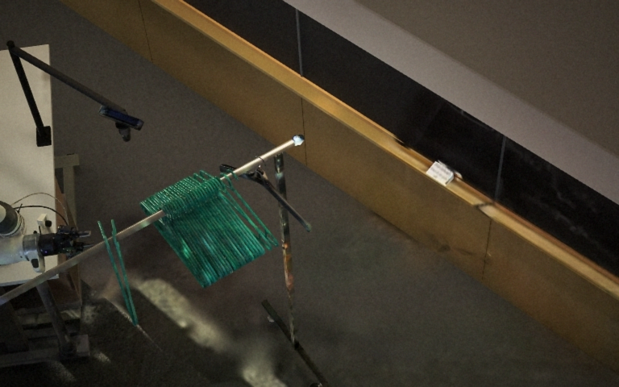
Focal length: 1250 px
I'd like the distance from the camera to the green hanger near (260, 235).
about 415 cm
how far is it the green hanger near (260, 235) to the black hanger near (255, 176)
about 21 cm
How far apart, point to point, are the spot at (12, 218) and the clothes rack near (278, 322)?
about 164 cm
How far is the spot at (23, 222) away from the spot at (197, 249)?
about 60 cm
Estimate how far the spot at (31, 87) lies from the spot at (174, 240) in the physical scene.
about 156 cm
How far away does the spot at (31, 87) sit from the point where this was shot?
about 544 cm
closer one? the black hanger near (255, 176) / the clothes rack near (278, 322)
the black hanger
